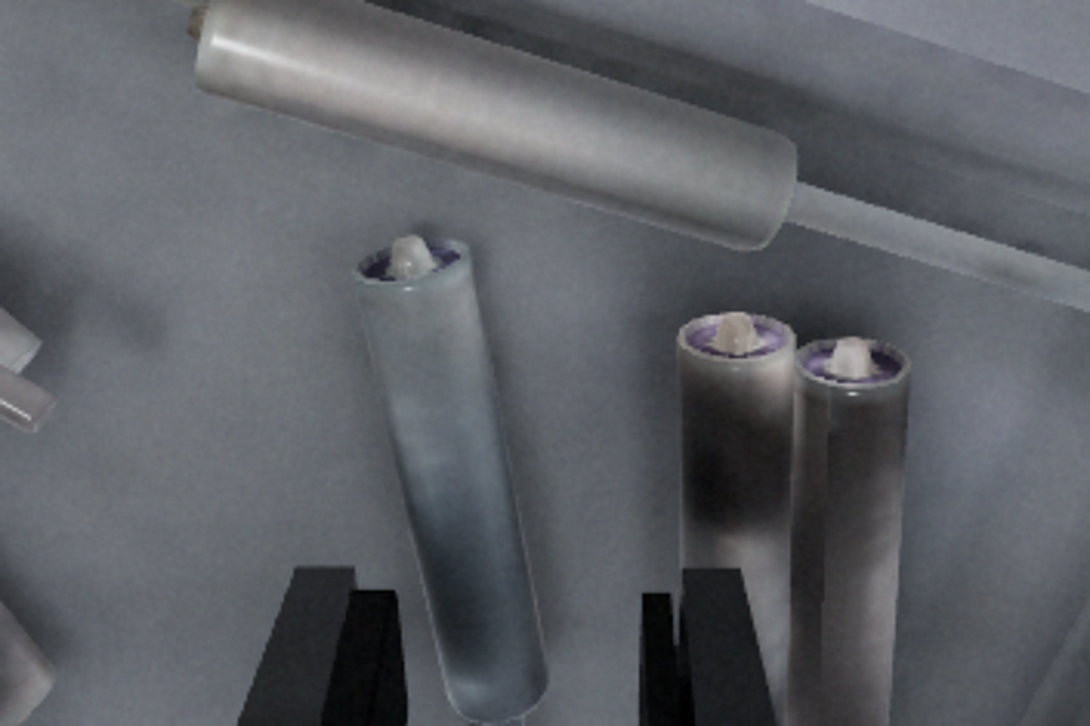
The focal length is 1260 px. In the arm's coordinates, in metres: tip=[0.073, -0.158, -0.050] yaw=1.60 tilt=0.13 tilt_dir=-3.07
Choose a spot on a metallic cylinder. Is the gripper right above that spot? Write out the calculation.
Metallic cylinder: pixel (483, 684)
Going straight down, the gripper lands at: (540, 413)
Offset right in the picture ≈ -0.006 m
Offset up in the picture ≈ -0.025 m
Picture right, in the arm's axes = (cos(yaw), sin(yaw)) = (cos(1.60), sin(1.60)) = (-0.029, 1.000)
Picture up, in the arm's axes = (-sin(yaw), cos(yaw)) = (-1.000, -0.029)
Move = offset right × picture right + offset up × picture up = -0.006 × (-0.029, 1.000) + (-0.025) × (-1.000, -0.029) = (0.025, -0.005) m
Target = tip + move = (0.073, -0.158) + (0.025, -0.005) = (0.098, -0.163) m
Length of the move = √(0.025² + (-0.005)²) = 0.025 m
Lined up (within 0.02 m)? 0.025 ≥ 0.02, so no
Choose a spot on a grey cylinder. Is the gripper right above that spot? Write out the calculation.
Grey cylinder: pixel (245, 63)
Going straight down, the gripper lands at: (540, 413)
Offset right in the picture ≈ -0.021 m
Offset up in the picture ≈ 0.037 m
Picture right, in the arm's axes = (cos(yaw), sin(yaw)) = (cos(1.60), sin(1.60)) = (-0.029, 1.000)
Picture up, in the arm's axes = (-sin(yaw), cos(yaw)) = (-1.000, -0.029)
Move = offset right × picture right + offset up × picture up = -0.021 × (-0.029, 1.000) + 0.037 × (-1.000, -0.029) = (-0.036, -0.022) m
Target = tip + move = (0.073, -0.158) + (-0.036, -0.022) = (0.037, -0.180) m
Length of the move = √((-0.036)² + (-0.022)²) = 0.042 m
Lined up (within 0.02 m)? 0.042 ≥ 0.02, so no
